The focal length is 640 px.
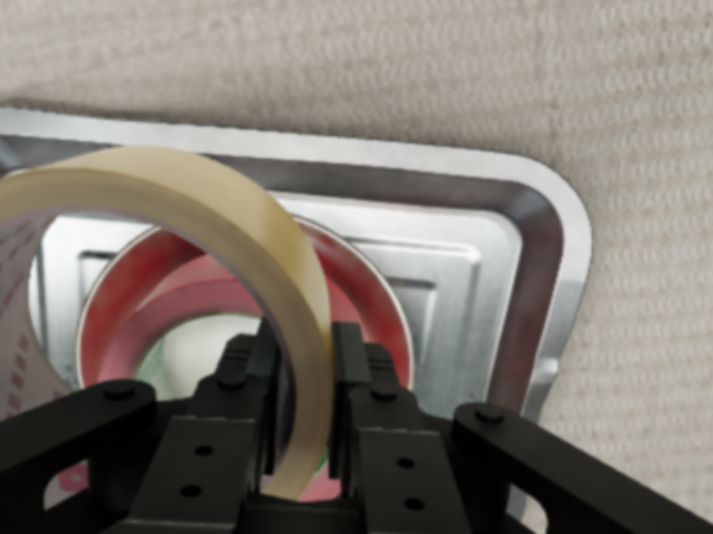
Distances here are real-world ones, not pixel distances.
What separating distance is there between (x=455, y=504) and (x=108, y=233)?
0.22 meters

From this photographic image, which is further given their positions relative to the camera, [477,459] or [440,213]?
[440,213]

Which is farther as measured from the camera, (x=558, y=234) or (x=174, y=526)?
(x=558, y=234)

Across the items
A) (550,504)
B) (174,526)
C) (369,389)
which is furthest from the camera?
(369,389)

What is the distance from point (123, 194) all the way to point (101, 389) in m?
0.04

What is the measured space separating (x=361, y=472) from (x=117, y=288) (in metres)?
0.20

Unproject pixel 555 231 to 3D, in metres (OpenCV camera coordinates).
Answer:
(0.076, -0.013, 0.252)

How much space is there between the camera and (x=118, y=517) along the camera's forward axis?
0.10m

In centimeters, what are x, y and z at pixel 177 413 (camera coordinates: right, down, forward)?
(-3.2, 2.6, 11.1)

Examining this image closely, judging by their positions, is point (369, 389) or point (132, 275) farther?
point (132, 275)

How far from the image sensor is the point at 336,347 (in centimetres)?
13.7

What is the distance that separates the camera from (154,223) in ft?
0.40

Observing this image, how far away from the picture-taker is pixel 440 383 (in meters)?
0.28

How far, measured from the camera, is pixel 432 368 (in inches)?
10.90

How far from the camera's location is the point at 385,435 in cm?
9.1

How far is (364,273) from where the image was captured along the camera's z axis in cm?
25.4

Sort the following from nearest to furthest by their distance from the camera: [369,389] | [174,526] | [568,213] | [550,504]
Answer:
[174,526] → [550,504] → [369,389] → [568,213]

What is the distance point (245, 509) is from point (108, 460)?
3.4 centimetres

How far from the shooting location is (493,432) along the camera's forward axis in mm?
105

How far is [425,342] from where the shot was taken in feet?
0.90

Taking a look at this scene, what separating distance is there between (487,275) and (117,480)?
0.19 meters

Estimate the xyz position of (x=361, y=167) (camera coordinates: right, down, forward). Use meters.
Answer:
(0.002, -0.036, 0.241)

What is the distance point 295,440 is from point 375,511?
6.3cm
